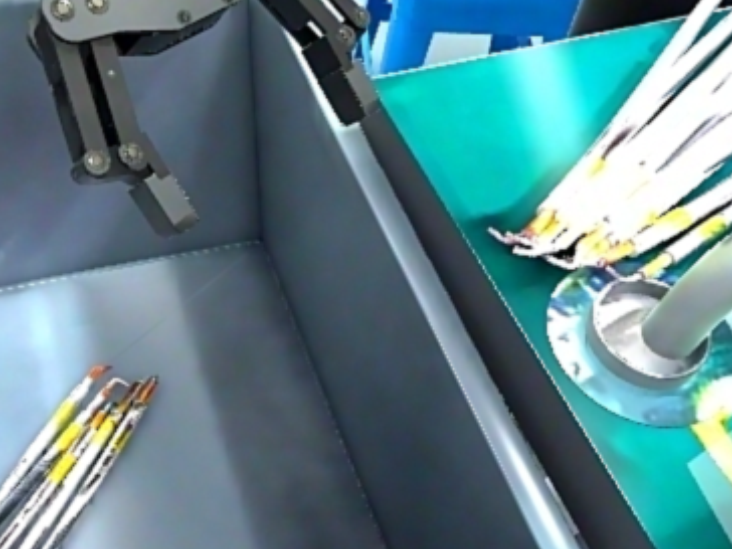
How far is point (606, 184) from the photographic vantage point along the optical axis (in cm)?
36.7

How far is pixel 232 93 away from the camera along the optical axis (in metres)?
0.58

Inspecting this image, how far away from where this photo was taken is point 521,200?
1.247ft

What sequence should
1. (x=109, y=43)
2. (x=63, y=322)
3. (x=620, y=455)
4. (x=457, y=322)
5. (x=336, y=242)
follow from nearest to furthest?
(x=109, y=43), (x=620, y=455), (x=457, y=322), (x=336, y=242), (x=63, y=322)

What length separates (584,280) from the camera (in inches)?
13.99

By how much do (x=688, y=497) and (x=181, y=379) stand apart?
37.6cm

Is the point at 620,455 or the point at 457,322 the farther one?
the point at 457,322

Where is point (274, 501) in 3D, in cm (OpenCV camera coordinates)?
(-6.0, 14.8, 54.4)

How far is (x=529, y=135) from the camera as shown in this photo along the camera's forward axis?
40.6 cm

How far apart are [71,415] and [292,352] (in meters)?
0.16

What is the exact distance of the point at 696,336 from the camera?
32.5 centimetres

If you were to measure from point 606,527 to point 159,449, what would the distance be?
1.082ft

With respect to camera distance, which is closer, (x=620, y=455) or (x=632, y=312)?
(x=620, y=455)

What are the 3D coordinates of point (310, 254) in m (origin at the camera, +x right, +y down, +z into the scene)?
(-0.036, -0.013, 0.538)

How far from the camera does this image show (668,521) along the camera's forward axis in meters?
0.30

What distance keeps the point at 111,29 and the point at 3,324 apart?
425mm

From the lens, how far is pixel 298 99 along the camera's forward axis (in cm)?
48.4
